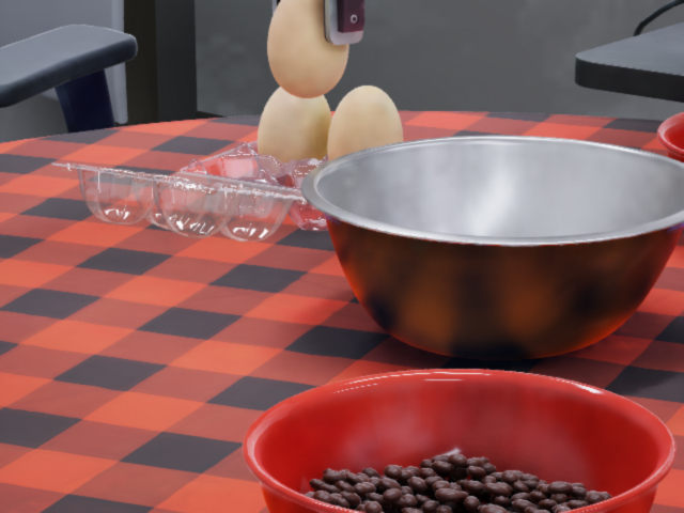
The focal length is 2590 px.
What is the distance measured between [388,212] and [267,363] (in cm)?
13.0

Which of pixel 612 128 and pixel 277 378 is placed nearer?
pixel 277 378

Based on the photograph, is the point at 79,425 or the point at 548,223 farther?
the point at 548,223

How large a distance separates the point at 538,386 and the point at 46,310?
35.7 centimetres

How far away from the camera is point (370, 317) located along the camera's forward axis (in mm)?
1297

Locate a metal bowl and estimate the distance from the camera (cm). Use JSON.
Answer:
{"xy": [534, 254], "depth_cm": 117.2}

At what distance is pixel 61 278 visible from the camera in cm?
136.6

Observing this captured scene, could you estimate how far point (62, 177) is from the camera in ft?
5.129

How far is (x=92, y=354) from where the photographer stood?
1.247m

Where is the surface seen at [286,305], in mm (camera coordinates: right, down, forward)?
(-28, 25, 1318)

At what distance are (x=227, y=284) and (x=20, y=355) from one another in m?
0.146

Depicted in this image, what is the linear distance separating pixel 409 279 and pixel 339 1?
0.798ft

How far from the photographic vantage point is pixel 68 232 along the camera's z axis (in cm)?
145.0

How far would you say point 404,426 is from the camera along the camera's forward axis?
41.23 inches

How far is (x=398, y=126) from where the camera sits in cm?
147.7

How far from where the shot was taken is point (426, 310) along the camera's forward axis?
120.3 cm

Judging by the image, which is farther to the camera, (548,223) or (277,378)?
(548,223)

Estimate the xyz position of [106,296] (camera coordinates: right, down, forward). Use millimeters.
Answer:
(-122, 21, 1335)

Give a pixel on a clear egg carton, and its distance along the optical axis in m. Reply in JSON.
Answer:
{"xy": [263, 198], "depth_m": 1.369}
